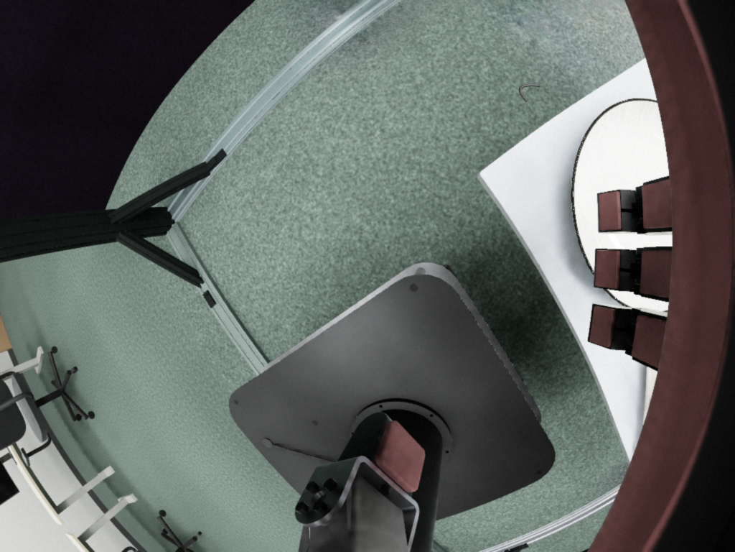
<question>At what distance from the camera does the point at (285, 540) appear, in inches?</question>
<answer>53.5</answer>
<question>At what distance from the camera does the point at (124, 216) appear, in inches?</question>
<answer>32.7</answer>
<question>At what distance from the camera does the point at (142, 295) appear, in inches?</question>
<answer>48.4</answer>
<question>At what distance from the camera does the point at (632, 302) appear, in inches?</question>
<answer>8.2</answer>
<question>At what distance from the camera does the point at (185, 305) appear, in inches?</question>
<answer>45.8</answer>
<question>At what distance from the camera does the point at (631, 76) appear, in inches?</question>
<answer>7.6</answer>
